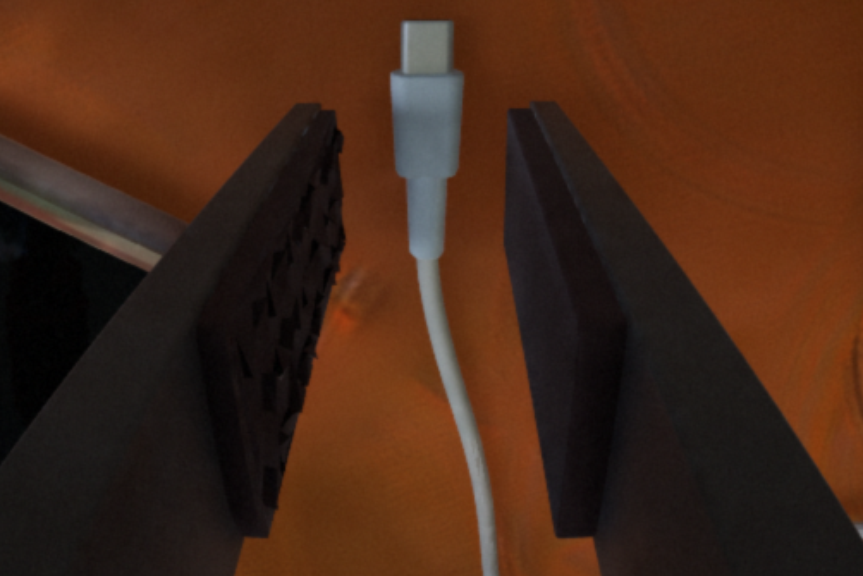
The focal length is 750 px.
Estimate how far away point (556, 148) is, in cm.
7.5
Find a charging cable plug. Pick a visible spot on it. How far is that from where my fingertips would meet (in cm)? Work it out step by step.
Where the fingertips would meet: at (426, 178), depth: about 9.8 cm
Charging cable plug: at (413, 121), depth: about 9.7 cm
Ahead = object depth - fingertip depth = 9.7 - 9.8 = -0.1 cm
Right of the fingertips: about -0.2 cm
Down from the fingertips: about -0.8 cm
Straight-line distance = sqrt(ahead^2 + right^2 + down^2) = sqrt((-0.1)^2 + (-0.2)^2 + (-0.8)^2) = 0.8 cm
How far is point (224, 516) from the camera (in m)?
0.05
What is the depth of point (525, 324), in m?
0.07
